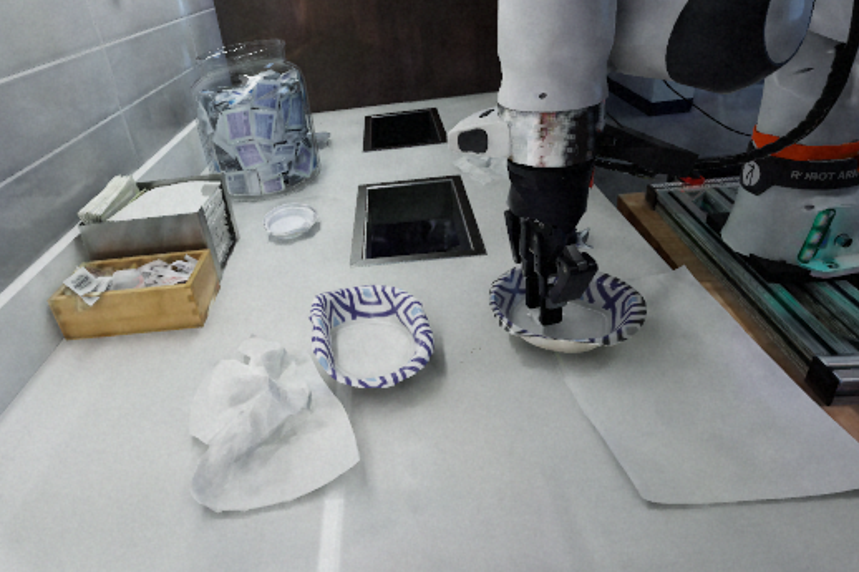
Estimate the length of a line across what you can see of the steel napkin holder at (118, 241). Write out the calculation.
True size ≈ 21.6 cm
Edges: (82, 243), (237, 225)
Size in the image = √((237 − 82)² + (243 − 225)²) = 156 px
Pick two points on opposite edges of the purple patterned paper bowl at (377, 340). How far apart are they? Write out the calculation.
True size ≈ 12.0 cm
Edges: (311, 343), (431, 330)
Size in the image = √((431 − 311)² + (343 − 330)²) = 121 px
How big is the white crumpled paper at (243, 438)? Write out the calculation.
True size ≈ 14.5 cm
Edges: (194, 472), (325, 384)
Size in the image = √((325 − 194)² + (472 − 384)²) = 158 px
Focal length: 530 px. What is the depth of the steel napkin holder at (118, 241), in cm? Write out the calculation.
Distance = focal length × true size / size in the image = 530 × 21.6 / 156 = 73.4 cm
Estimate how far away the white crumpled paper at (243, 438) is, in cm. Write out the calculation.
Distance = focal length × true size / size in the image = 530 × 14.5 / 158 = 48.6 cm
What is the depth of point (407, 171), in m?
1.019
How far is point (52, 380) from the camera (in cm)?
60.3
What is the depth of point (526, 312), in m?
0.594
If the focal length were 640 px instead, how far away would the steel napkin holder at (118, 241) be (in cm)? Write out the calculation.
Distance = focal length × true size / size in the image = 640 × 21.6 / 156 = 88.6 cm
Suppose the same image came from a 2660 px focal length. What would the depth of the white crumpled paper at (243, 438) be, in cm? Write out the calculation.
Distance = focal length × true size / size in the image = 2660 × 14.5 / 158 = 244.1 cm
